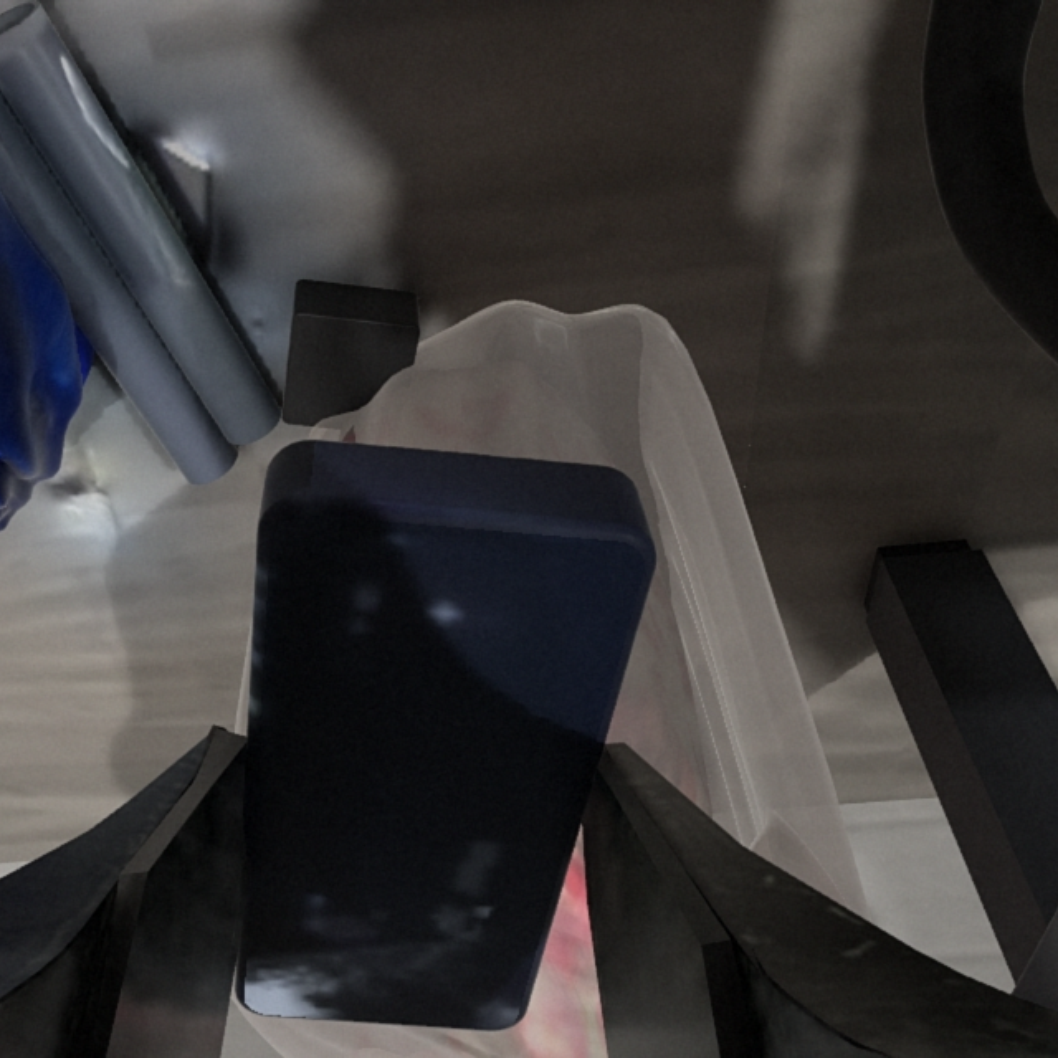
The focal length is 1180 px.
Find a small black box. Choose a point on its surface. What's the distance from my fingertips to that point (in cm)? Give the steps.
Where the fingertips would meet: at (413, 730), depth ≈ 14.3 cm
Small black box: at (333, 366), depth ≈ 42.2 cm
Forward = object depth − fingertip depth = 42.2 − 14.3 = 27.9 cm
Right of the fingertips ≈ -1.9 cm
Down from the fingertips ≈ -8.3 cm
Distance = √(forward² + right² + down²) = √(27.9² + (-1.9)² + (-8.3)²) = 29.2 cm
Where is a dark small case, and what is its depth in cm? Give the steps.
Position in the image: (473, 609)
Edges: (248, 725), (603, 749)
Size in pixels = √((603 − 248)² + (749 − 725)²) = 356 px
Real size ≈ 4.0 cm
Depth = focal length × real size / size in pixels = 1180 × 4.0 / 356 = 13.3 cm
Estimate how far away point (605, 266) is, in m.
0.42
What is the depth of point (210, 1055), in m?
0.12
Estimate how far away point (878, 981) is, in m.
0.08
